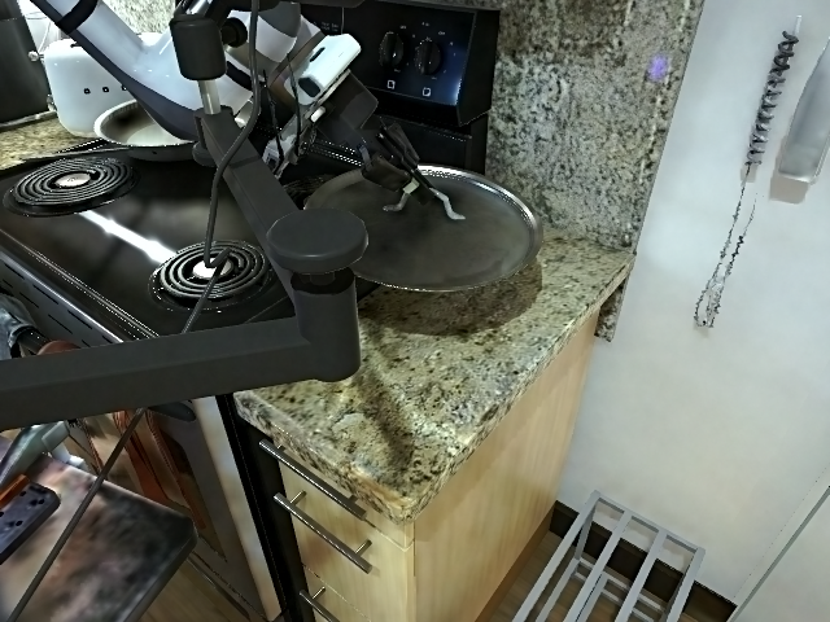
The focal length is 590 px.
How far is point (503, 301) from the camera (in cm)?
87.9
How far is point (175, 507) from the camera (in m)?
1.089
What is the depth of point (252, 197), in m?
0.319
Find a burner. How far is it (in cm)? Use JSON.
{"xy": [79, 197], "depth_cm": 100.7}
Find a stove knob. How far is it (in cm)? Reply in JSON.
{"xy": [392, 58], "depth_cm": 95.2}
